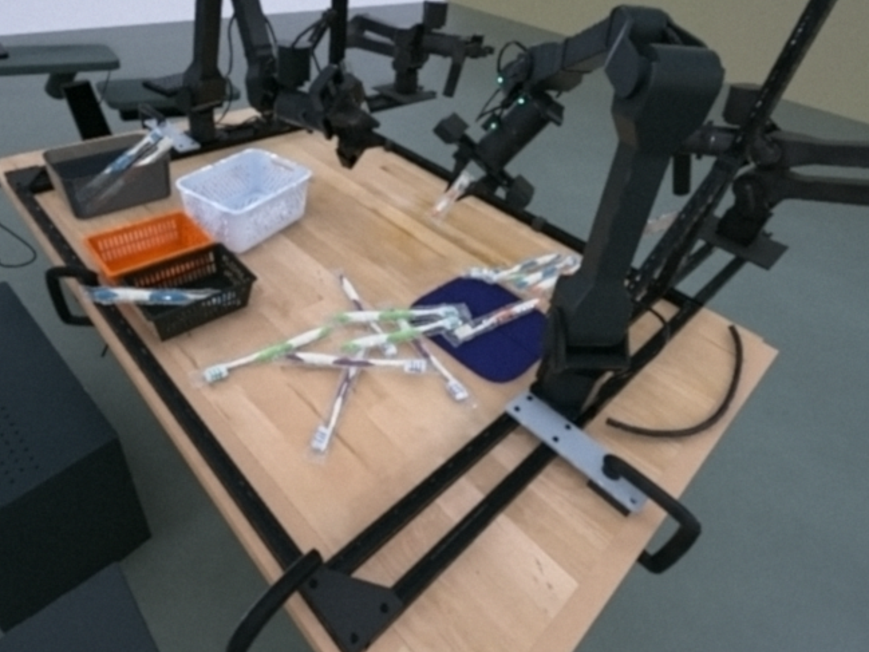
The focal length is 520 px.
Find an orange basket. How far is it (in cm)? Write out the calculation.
Pixel: (174, 247)
Opposite edges: (99, 264), (192, 219)
Size in the image = √((192 − 99)² + (264 − 219)²) = 103 px
Real size ≈ 16.0 cm
Distance = focal length × real size ÷ size in the image = 520 × 16.0 ÷ 103 = 80.8 cm
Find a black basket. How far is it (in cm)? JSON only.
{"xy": [174, 326], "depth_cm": 69.2}
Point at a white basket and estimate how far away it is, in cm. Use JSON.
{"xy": [230, 221], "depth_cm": 82.7}
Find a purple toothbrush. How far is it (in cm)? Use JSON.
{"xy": [340, 394], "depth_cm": 64.0}
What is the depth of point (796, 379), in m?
1.848
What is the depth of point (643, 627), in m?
1.173
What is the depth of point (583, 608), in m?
0.490
